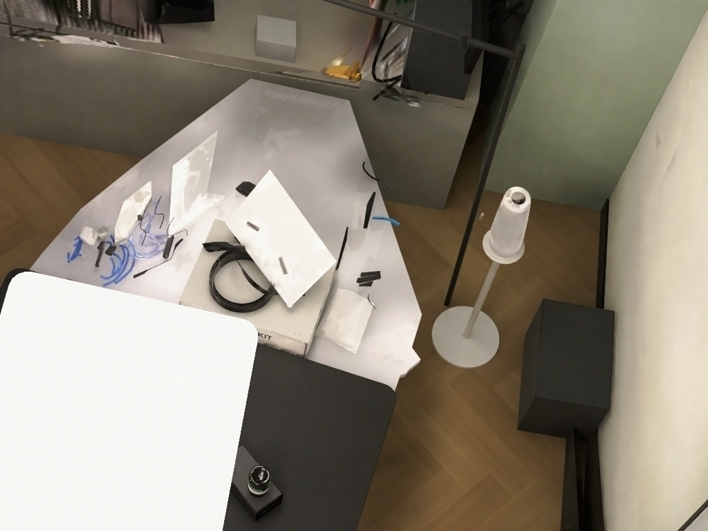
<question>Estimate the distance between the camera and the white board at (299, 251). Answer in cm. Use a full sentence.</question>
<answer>Looking through the camera, the white board at (299, 251) is about 439 centimetres away.</answer>
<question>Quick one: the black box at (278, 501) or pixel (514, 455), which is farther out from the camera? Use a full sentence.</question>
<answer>Of pixel (514, 455) and the black box at (278, 501), the one farther from the camera is pixel (514, 455).</answer>
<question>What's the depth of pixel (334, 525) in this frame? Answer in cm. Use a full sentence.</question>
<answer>The image puts pixel (334, 525) at a depth of 422 centimetres.</answer>
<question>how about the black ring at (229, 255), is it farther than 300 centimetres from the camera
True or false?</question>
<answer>True.</answer>
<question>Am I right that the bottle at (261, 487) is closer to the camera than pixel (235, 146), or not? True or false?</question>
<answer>True.</answer>
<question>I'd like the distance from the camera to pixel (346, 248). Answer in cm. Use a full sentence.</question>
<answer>The depth of pixel (346, 248) is 471 centimetres.</answer>
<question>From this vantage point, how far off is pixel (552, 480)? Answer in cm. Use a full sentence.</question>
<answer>The distance between the camera and pixel (552, 480) comes out to 516 centimetres.</answer>
